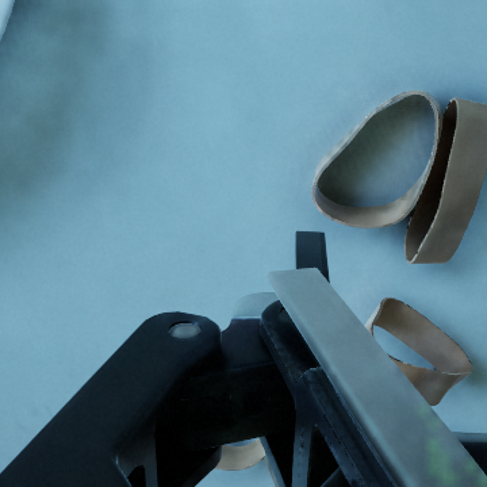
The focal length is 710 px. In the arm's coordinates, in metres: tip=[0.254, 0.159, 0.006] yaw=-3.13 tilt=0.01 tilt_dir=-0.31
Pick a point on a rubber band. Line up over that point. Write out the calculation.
Rubber band: at (463, 176)
Where the gripper would land: (384, 178)
Offset right in the image ≈ 0.022 m
Offset up in the image ≈ 0.008 m
Image right, in the arm's axes = (cos(yaw), sin(yaw)) = (cos(-3.13), sin(-3.13)) = (-1.000, -0.012)
Image up, in the arm's axes = (-sin(yaw), cos(yaw)) = (0.012, -1.000)
Move = offset right × image right + offset up × image up = 0.022 × (-1.000, -0.012) + 0.008 × (0.012, -1.000) = (-0.022, -0.008) m
Goal = tip + move = (0.254, 0.159) + (-0.022, -0.008) = (0.232, 0.151) m
Length of the move = √((-0.022)² + (-0.008)²) = 0.023 m
Lined up before moving (within 0.02 m)? 0.023 ≥ 0.02, so no
